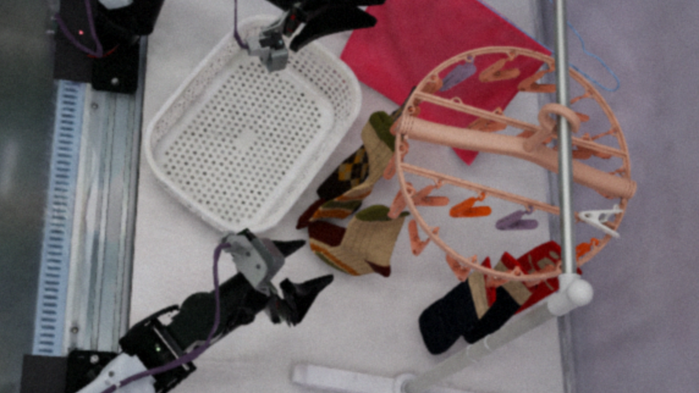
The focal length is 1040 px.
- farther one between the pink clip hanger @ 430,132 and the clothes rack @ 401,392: clothes rack
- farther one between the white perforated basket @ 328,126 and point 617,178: white perforated basket @ 328,126
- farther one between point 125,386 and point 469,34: point 469,34
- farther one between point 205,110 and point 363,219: point 205,110
